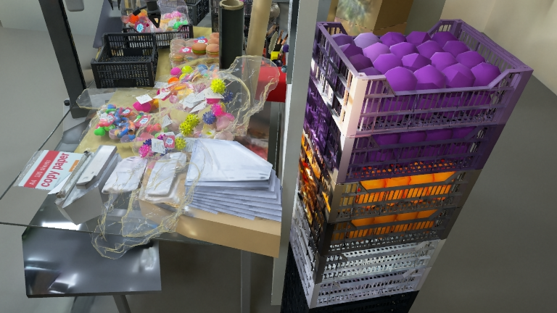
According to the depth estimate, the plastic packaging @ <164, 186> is 1.13 m from the camera.
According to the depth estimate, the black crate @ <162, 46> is 2.35 m from the camera.
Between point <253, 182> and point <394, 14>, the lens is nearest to point <253, 182>.
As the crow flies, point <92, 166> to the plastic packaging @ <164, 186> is 0.44 m.
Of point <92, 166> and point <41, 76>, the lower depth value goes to point <92, 166>.
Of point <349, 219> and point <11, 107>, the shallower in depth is point <349, 219>.
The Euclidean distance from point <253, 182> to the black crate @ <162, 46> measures 1.42 m.
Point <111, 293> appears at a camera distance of 1.34 m.
